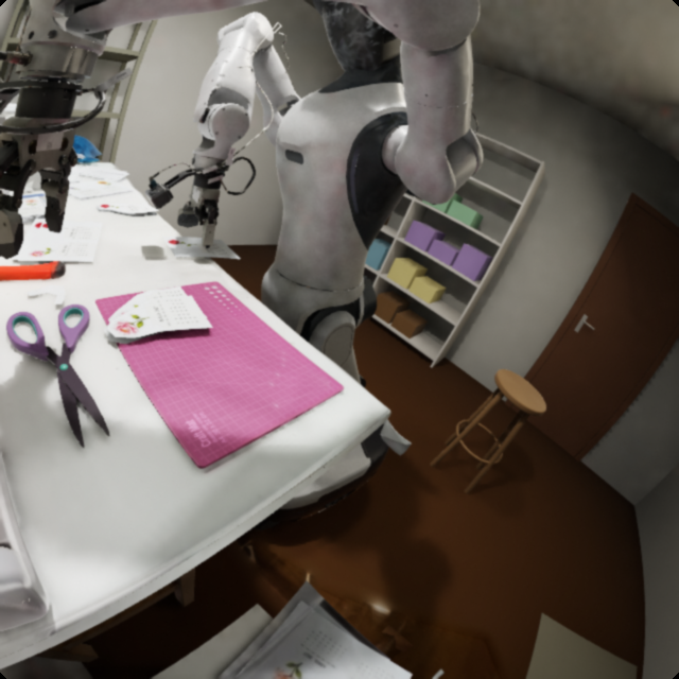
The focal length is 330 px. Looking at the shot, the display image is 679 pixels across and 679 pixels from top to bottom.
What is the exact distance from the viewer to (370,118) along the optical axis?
465 mm

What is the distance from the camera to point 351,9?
37.3 centimetres

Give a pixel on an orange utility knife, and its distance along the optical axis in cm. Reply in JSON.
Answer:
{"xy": [13, 271], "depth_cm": 30.9}

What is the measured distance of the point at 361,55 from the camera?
457mm

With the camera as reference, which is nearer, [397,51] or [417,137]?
[417,137]

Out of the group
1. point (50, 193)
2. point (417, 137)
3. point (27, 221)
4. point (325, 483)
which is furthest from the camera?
point (325, 483)

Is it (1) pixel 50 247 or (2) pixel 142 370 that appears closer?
(2) pixel 142 370

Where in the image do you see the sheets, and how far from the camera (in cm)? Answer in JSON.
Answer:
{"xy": [309, 596], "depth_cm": 38.4}

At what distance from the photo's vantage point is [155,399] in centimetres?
29.0

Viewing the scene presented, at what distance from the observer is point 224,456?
0.274m

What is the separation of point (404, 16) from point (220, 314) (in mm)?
443

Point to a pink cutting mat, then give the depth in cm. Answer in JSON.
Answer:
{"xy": [199, 388], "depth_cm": 32.9}

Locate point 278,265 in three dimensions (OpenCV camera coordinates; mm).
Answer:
(-139, -169, 728)

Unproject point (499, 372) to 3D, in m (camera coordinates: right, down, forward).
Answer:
(0.801, 0.168, 1.507)

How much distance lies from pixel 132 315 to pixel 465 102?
1.652 ft

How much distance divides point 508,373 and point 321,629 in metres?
1.529

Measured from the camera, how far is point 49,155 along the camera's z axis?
0.171 metres

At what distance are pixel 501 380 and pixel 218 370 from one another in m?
1.428

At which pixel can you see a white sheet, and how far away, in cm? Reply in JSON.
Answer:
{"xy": [81, 237], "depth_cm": 48.3}

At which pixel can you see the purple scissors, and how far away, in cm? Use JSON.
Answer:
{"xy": [69, 380], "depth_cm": 24.8}

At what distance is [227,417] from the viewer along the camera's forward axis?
312 mm

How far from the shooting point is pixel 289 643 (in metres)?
0.304
